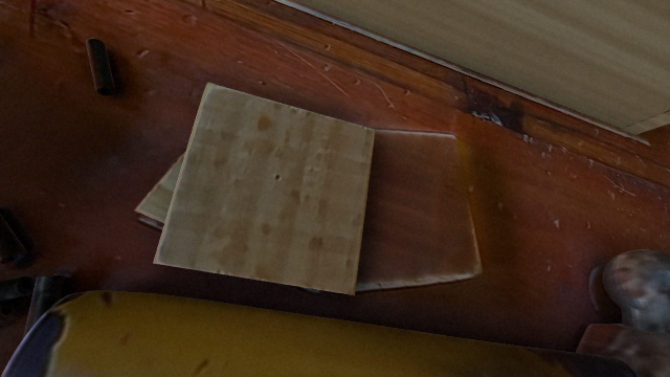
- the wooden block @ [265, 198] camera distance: 74 mm.
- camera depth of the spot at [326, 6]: 106 mm.
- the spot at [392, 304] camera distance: 84 mm.
